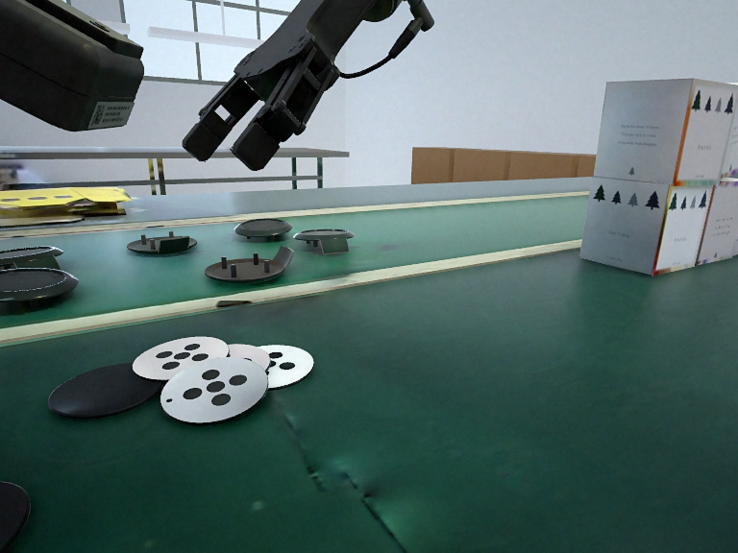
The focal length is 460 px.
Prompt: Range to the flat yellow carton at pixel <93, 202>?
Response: About 80.7 cm.

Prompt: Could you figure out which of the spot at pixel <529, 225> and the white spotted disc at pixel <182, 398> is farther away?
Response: The spot at pixel <529, 225>.

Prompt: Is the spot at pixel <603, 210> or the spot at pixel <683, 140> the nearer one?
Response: The spot at pixel <683, 140>.

